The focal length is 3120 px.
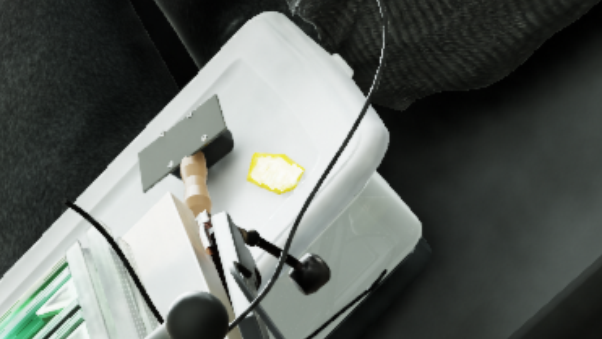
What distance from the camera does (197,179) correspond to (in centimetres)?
273.4

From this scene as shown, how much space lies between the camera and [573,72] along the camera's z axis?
272.0 centimetres

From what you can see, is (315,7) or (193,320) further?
(315,7)

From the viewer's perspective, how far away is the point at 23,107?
2.997m

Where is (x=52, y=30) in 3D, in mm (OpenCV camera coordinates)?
(-239, -134, 3008)

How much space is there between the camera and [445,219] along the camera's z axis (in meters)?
2.714

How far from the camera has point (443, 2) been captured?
2.749 m

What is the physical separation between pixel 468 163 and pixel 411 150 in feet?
0.350

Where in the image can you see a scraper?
[200,127]

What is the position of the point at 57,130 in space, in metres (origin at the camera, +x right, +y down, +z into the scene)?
(-0.235, -0.038, 3.008)

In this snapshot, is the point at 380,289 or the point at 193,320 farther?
the point at 380,289

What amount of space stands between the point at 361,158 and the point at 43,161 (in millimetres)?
536

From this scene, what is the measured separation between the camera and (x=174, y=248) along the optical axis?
234.8cm

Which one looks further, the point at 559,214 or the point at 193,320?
the point at 559,214

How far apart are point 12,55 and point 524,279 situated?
0.672 metres

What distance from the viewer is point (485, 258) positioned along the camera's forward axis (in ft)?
8.591

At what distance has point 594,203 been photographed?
2.549 m

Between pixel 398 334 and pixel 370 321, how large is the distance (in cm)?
5.0
